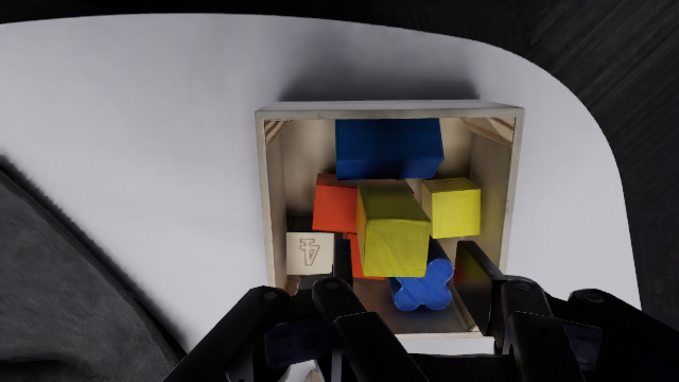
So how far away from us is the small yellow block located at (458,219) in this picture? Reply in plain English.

Estimated at 9.3 inches.

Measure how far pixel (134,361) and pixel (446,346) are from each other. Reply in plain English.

approx 9.0 inches

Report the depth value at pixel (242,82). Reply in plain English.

About 9.6 inches.

